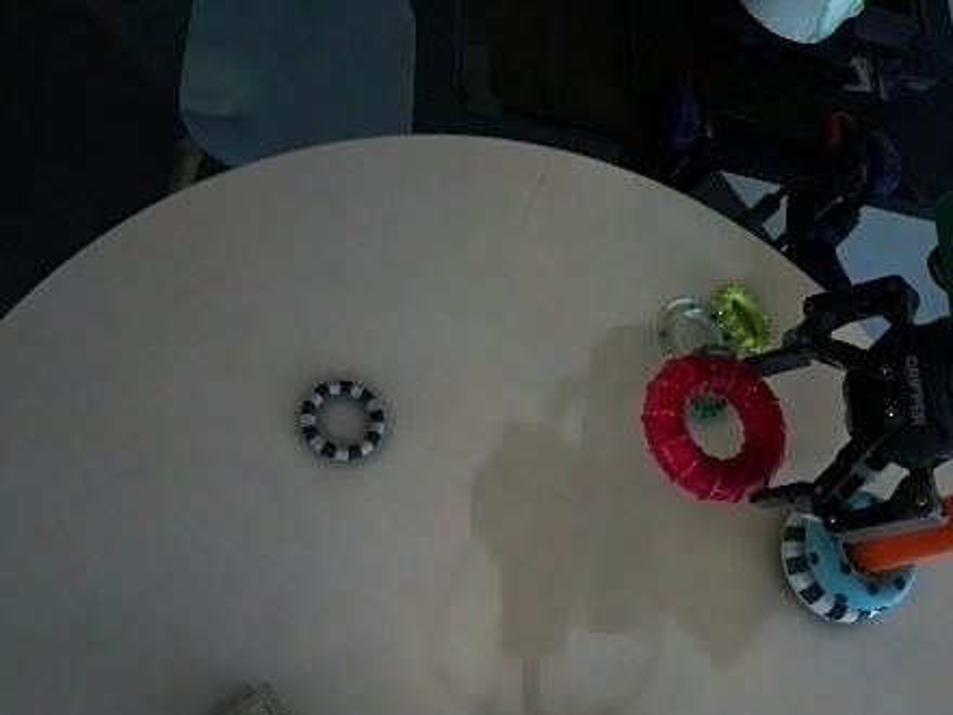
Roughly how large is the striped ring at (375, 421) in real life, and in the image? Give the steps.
Actual span ≈ 5.9 cm
Edges: (301, 419), (383, 419)
Apparent span = 383 − 301 = 82 px
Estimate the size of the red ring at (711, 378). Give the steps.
Actual span ≈ 9.1 cm
Edges: (652, 381), (776, 472)
Apparent span = √((776 − 652)² + (472 − 381)²) = 154 px
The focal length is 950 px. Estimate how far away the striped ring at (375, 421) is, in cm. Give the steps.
Distance from the camera = focal length × actual span / apparent span = 950 × 5.9 / 82 = 68.4 cm
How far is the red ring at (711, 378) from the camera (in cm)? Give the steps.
Distance from the camera = focal length × actual span / apparent span = 950 × 9.1 / 154 = 56.1 cm
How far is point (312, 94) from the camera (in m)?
1.501
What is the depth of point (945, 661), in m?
0.807
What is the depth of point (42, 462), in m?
0.623
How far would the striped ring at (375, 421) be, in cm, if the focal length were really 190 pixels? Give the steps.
Distance from the camera = focal length × actual span / apparent span = 190 × 5.9 / 82 = 13.7 cm
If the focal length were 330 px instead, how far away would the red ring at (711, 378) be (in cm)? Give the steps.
Distance from the camera = focal length × actual span / apparent span = 330 × 9.1 / 154 = 19.5 cm
